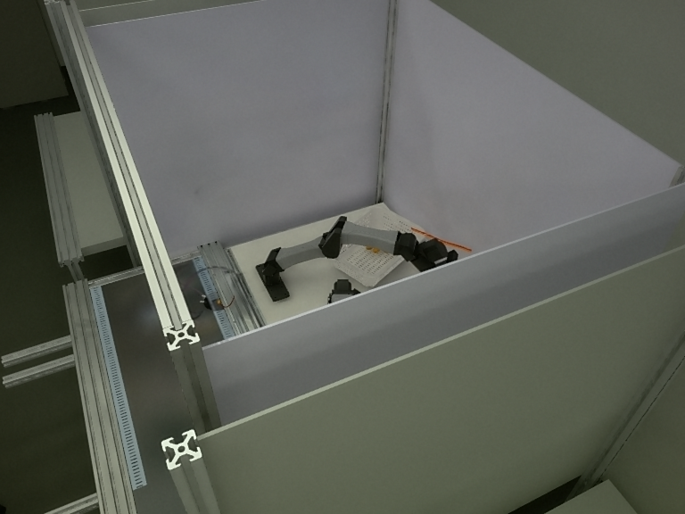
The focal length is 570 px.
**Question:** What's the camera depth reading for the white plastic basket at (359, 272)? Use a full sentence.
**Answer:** The white plastic basket at (359, 272) is at a depth of 2.09 m.

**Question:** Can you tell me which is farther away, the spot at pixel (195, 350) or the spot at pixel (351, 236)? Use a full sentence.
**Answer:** Of the spot at pixel (195, 350) and the spot at pixel (351, 236), the more distant from the viewpoint is the spot at pixel (351, 236).

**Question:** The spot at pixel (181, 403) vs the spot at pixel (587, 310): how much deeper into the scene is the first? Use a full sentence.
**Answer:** The spot at pixel (181, 403) is farther from the camera than the spot at pixel (587, 310) by 0.82 m.

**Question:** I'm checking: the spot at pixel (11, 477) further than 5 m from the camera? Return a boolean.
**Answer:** False

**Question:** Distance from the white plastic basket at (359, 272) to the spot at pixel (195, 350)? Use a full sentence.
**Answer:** The spot at pixel (195, 350) and the white plastic basket at (359, 272) sit about 1.36 m from each other.

